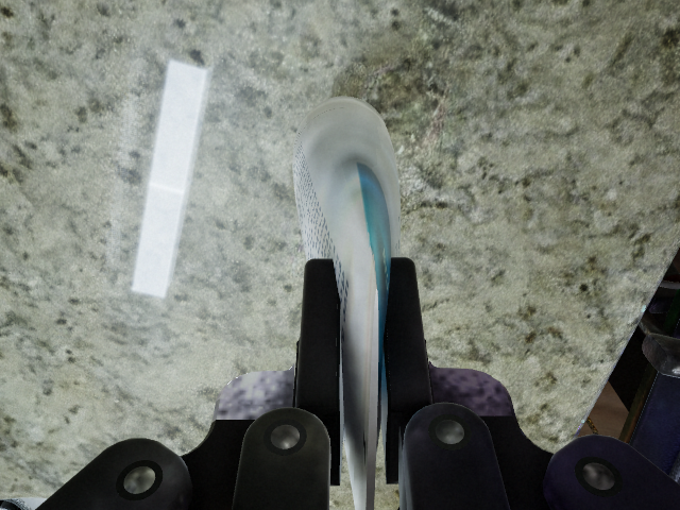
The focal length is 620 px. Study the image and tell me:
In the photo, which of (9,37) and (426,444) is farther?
(9,37)

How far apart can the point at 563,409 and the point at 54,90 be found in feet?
1.034

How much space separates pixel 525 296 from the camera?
0.327 m

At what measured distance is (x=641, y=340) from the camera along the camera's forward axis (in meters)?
0.653

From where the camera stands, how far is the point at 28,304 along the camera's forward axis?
0.331 metres

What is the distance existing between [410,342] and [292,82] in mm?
207

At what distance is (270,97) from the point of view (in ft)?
0.939

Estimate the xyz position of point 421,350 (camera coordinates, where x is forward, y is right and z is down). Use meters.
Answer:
(0.100, 0.013, 0.015)

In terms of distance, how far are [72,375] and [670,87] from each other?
34.0 cm

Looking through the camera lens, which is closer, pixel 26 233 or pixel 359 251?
pixel 359 251

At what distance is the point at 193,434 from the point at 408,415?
300mm

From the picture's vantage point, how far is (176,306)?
1.085 feet

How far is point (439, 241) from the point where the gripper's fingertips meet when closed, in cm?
19.4

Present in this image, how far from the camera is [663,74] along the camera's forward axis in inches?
11.07

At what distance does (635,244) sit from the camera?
0.315 metres

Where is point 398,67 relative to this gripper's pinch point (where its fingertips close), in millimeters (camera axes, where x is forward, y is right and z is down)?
(153, 23, -93)

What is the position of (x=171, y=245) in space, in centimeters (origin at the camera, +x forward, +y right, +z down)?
(31.7, -8.6, -0.5)

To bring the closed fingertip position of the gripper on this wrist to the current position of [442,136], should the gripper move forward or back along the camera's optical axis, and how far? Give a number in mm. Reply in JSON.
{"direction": "forward", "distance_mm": 166}

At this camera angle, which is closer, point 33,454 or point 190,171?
point 190,171

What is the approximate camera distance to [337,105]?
0.222 metres

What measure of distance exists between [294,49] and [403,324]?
204mm

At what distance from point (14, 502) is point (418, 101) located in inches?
21.76

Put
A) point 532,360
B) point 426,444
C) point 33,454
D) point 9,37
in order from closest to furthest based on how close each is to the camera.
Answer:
point 426,444 → point 9,37 → point 532,360 → point 33,454

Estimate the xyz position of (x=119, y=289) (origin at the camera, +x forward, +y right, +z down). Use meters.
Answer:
(0.327, -0.116, 0.018)

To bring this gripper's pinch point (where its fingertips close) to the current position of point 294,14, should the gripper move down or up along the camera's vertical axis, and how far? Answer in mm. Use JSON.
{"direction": "up", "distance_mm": 114}

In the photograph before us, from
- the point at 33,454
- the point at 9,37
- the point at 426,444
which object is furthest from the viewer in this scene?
the point at 33,454

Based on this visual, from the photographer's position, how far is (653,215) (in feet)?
1.012
